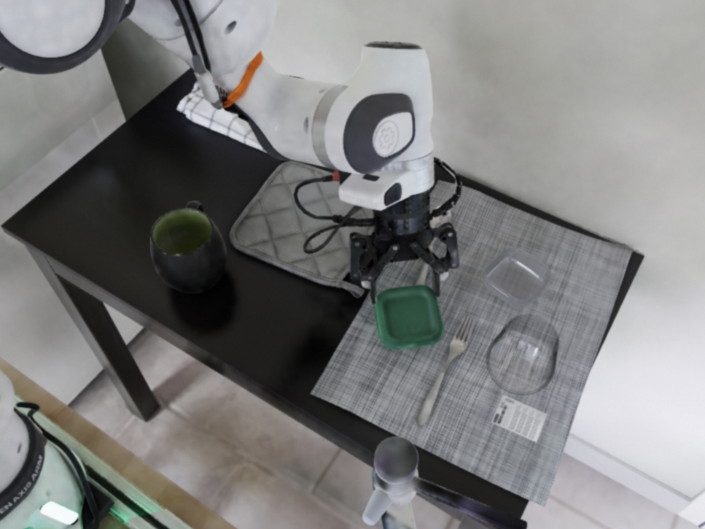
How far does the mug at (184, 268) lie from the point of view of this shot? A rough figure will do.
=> 95 cm
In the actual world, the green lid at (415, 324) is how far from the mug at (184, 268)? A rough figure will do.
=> 33 cm
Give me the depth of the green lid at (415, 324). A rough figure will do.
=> 93 cm
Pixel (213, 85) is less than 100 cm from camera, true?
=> yes
